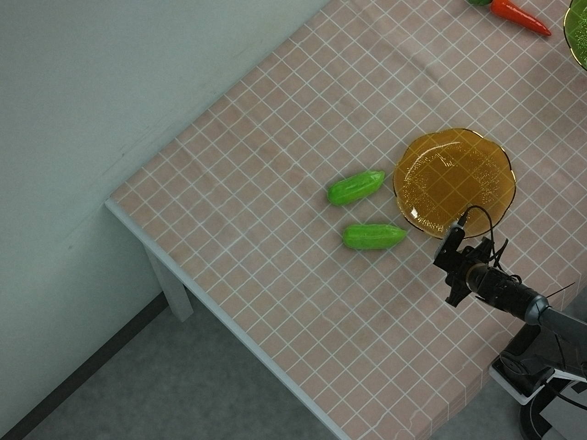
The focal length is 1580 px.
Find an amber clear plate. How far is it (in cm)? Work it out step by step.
Pixel: (470, 173)
Opposite edges: (395, 195), (511, 169)
Size in pixels = sqrt((511 - 395)^2 + (195 - 169)^2) = 119 px
Real size: about 24.4 cm
Depth = focal length * real size / size in pixels = 1580 * 24.4 / 119 = 324.0 cm
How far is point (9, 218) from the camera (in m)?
3.02
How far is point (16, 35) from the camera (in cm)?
257.5
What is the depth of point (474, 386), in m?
3.14
